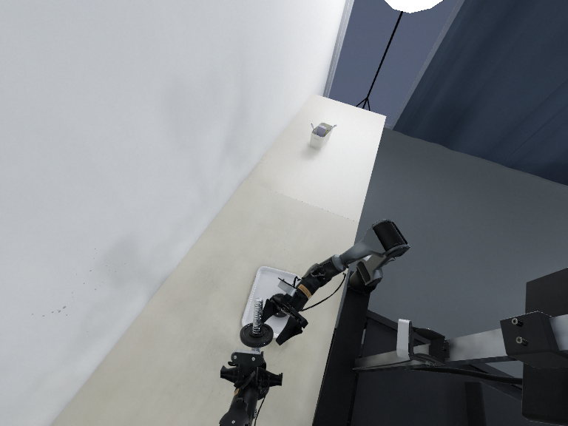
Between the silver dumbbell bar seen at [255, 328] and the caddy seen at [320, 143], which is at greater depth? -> The caddy.
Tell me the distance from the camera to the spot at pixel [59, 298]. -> 51 cm.
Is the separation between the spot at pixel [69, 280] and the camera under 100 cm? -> Yes.
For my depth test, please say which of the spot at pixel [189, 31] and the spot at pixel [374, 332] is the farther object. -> The spot at pixel [374, 332].
